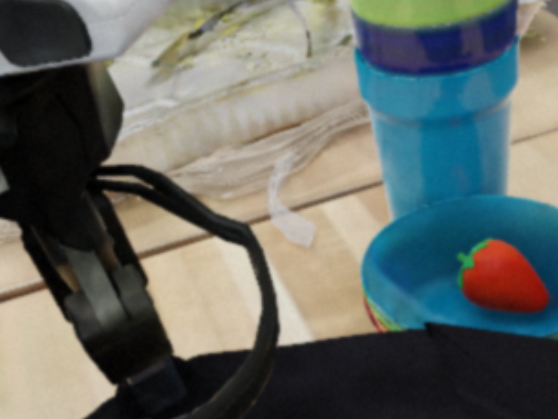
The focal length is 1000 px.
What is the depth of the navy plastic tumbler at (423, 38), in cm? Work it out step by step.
Physical size ≈ 8.3 cm
Opposite edges: (358, 50), (519, 21)
Apparent size = √((519 - 358)² + (50 - 21)²) = 164 px
Depth = focal length · physical size / apparent size = 1000 · 8.3 / 164 = 50.6 cm
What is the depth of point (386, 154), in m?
0.574
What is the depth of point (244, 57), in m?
0.940
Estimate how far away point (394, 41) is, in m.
0.521
